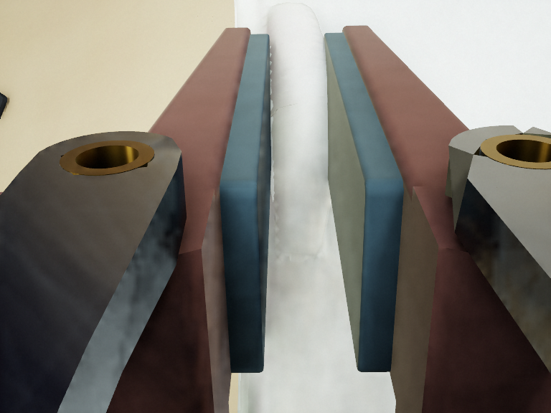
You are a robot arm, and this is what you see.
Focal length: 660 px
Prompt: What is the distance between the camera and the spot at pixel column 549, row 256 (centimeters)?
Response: Approx. 3.0 centimeters.

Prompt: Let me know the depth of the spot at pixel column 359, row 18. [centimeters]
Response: Approx. 12.3 centimeters.

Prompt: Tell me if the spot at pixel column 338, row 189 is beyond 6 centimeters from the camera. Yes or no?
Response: Yes.

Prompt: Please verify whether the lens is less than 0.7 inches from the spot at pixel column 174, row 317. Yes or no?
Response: No.

